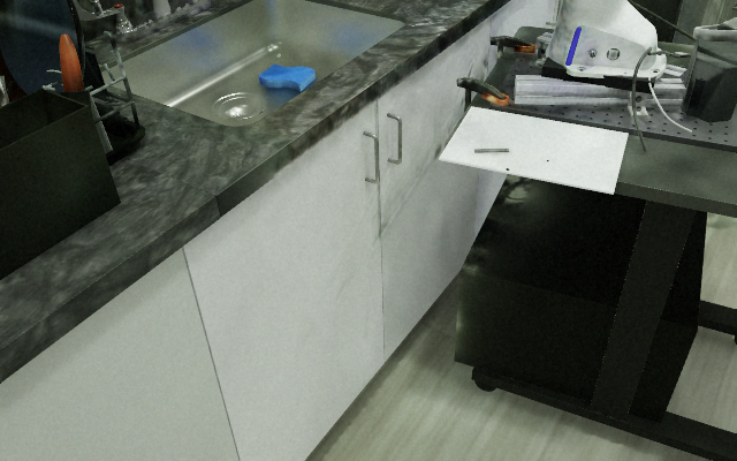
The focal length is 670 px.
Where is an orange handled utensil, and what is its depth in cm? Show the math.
Position in the image: (75, 84)
Opposite edges: (66, 34), (73, 90)
Apparent size = √((73 - 66)² + (90 - 34)²) = 56 px
Actual size ≈ 7.3 cm
Depth = focal length · actual size / apparent size = 670 · 7.3 / 56 = 87.3 cm
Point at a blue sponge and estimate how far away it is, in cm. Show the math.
Position in the image: (285, 75)
Opposite edges: (260, 74), (314, 80)
Apparent size = √((314 - 260)² + (80 - 74)²) = 54 px
Actual size ≈ 12.0 cm
Depth = focal length · actual size / apparent size = 670 · 12.0 / 54 = 148.9 cm
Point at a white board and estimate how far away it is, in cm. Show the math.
Position in the image: (570, 161)
Opposite edges: (454, 131), (620, 163)
Apparent size = √((620 - 454)² + (163 - 131)²) = 169 px
Actual size ≈ 29.3 cm
Depth = focal length · actual size / apparent size = 670 · 29.3 / 169 = 116.2 cm
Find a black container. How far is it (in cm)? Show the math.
Position in the image: (48, 133)
Opposite edges: (14, 100), (99, 216)
Apparent size = √((99 - 14)² + (216 - 100)²) = 144 px
Actual size ≈ 17.3 cm
Depth = focal length · actual size / apparent size = 670 · 17.3 / 144 = 80.5 cm
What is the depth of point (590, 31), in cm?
122.4
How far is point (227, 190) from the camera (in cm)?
93.1
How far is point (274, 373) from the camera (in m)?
1.225
